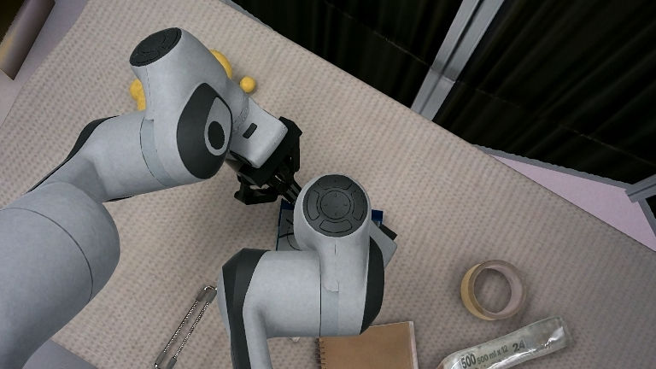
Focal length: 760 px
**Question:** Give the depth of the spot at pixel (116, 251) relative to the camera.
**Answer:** 0.674 m

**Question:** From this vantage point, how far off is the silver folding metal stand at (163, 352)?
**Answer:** 1.144 m

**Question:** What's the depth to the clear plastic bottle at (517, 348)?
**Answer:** 1.129 m

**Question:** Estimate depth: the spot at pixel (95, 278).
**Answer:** 0.643 m

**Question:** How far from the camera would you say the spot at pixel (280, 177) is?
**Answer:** 1.087 m

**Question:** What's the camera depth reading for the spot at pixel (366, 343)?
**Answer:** 1.155 m

